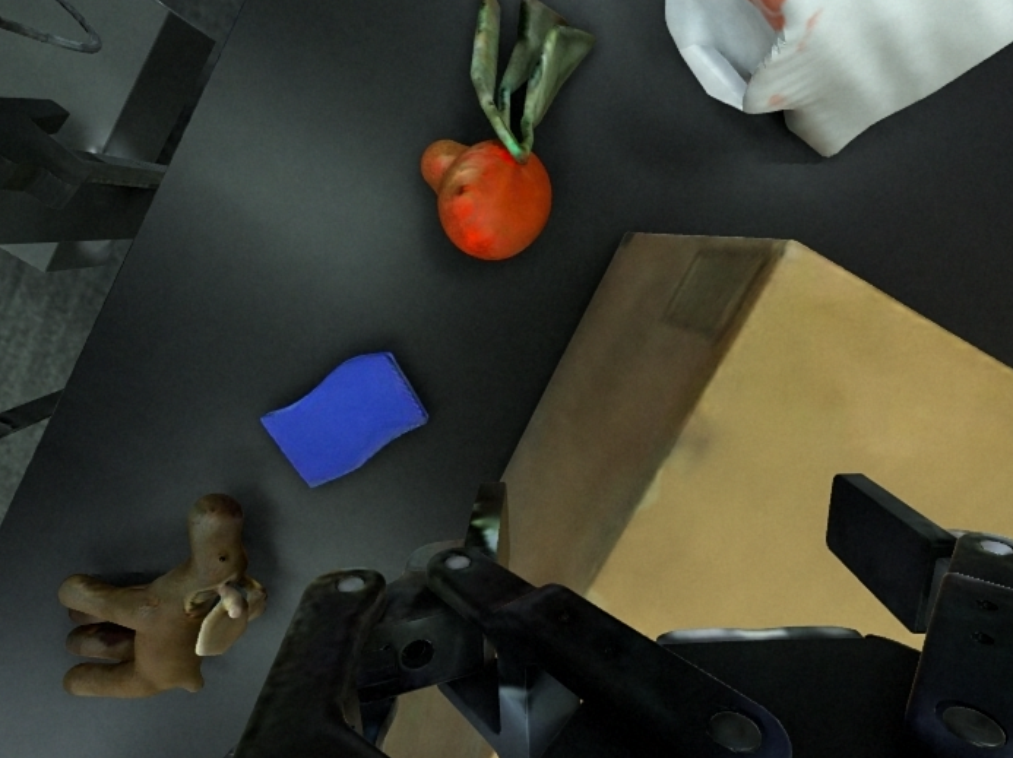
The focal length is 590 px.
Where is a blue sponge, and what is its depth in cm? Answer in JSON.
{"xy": [347, 403], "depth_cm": 45.8}
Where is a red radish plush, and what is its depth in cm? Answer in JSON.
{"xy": [493, 178], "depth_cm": 37.4}
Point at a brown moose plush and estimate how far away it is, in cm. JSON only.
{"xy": [176, 621], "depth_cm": 46.5}
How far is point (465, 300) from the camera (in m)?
0.46
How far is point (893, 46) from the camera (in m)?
0.33
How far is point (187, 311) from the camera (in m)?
0.45
